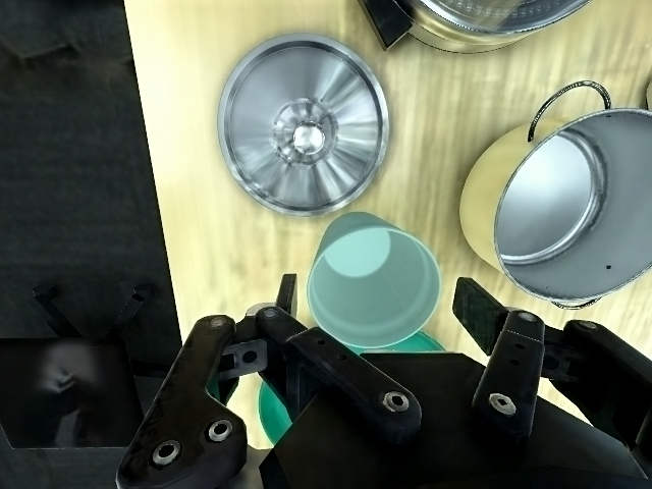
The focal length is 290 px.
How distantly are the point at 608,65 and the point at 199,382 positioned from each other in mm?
305

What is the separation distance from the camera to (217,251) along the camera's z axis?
238 millimetres

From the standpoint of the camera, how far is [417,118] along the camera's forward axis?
21.0 centimetres

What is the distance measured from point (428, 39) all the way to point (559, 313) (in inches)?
10.01

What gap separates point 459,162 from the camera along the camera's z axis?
8.67 inches

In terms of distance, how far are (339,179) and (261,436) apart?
274mm

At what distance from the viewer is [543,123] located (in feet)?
0.604

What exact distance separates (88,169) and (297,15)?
1039mm

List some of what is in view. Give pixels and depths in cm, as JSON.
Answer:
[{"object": "small silver metal pot", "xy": [596, 219], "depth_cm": 23.0}, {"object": "teal cup", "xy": [352, 300], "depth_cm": 21.6}, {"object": "silver metal lid", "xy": [318, 116], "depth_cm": 19.9}]

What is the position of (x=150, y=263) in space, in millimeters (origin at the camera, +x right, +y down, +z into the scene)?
(-616, 66, 1027)

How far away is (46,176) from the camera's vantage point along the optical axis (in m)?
0.925

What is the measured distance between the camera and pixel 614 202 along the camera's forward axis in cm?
21.8

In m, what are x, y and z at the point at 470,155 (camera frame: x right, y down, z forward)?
(0.108, -0.067, 0.219)

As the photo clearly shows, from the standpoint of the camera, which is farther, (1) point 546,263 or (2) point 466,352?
(2) point 466,352

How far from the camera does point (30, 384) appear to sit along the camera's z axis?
0.839 m

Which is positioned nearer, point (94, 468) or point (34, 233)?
point (34, 233)

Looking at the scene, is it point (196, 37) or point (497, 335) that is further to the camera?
point (196, 37)

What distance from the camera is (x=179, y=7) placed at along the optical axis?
0.609 feet
